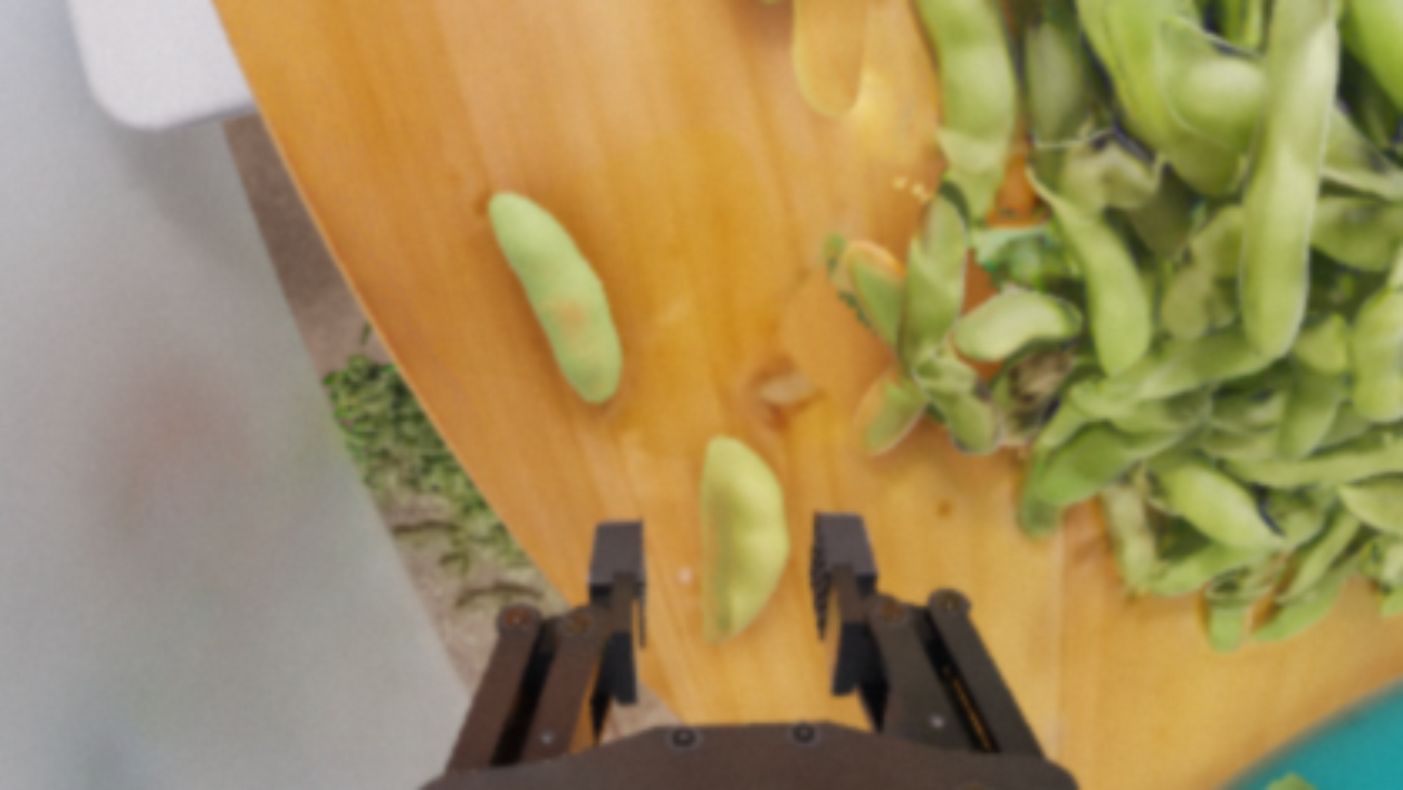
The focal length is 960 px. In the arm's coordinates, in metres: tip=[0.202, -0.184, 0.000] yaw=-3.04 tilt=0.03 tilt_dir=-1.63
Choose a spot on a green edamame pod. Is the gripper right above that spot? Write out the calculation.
Green edamame pod: at (751, 550)
Going straight down, the gripper lands at: (725, 504)
Error right in the picture ≈ 0.006 m
Error up in the picture ≈ -0.012 m
Picture right, in the arm's axes = (cos(yaw), sin(yaw)) = (cos(-3.04), sin(-3.04)) = (-0.995, -0.101)
Picture up, in the arm's axes = (-sin(yaw), cos(yaw)) = (0.101, -0.995)
Move = error right × picture right + error up × picture up = 0.006 × (-0.995, -0.101) + (-0.012) × (0.101, -0.995) = (-0.007, 0.011) m
Goal = tip + move = (0.202, -0.184) + (-0.007, 0.011) = (0.195, -0.173) m
Length of the move = √((-0.007)² + 0.011²) = 0.013 m
Lined up (within 0.02 m)? 0.013 < 0.02, so yes
